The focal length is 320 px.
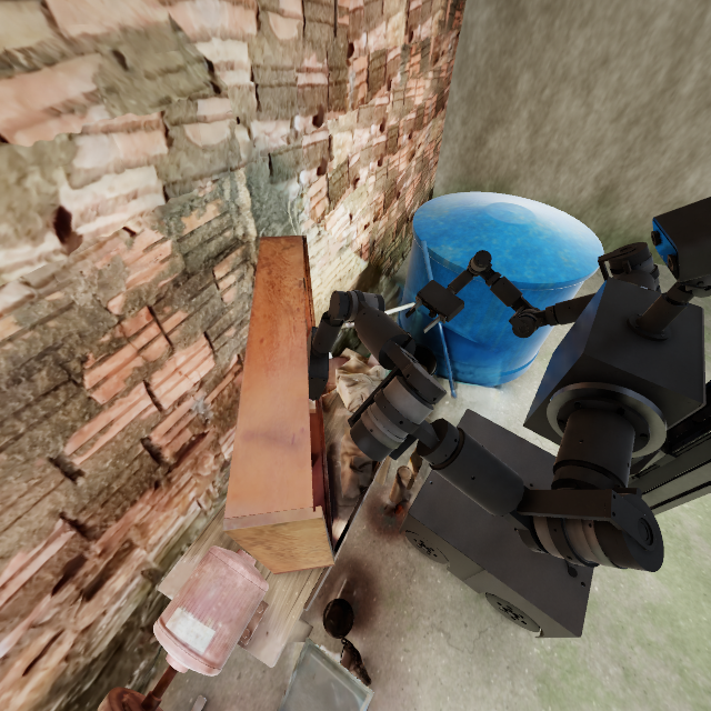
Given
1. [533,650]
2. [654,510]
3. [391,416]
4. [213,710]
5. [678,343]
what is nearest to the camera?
[391,416]

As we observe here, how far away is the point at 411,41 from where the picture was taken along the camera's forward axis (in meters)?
1.593

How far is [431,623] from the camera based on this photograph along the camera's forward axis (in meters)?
1.186

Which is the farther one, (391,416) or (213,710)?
(213,710)

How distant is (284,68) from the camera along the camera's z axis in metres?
0.852

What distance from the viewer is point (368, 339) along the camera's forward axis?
20.87 inches

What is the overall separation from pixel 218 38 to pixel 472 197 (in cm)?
153.1

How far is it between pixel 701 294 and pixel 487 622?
4.232 feet

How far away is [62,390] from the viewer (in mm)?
597

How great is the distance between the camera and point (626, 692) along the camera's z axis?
1081 millimetres

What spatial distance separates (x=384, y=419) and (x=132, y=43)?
0.730m

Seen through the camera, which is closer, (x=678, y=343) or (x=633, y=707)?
(x=678, y=343)

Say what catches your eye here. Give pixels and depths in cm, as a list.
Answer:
- faded red motor (238,603): 53.0 cm
- reddish brown wooden box (276,410): 50.3 cm

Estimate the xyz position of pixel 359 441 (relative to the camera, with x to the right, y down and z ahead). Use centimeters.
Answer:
(0.5, 11.9, 44.5)

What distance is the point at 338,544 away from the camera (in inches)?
27.84

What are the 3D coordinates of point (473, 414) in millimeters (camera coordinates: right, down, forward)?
(519, 261, 1410)

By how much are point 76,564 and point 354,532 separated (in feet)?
3.100

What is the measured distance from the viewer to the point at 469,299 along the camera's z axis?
152.3 cm
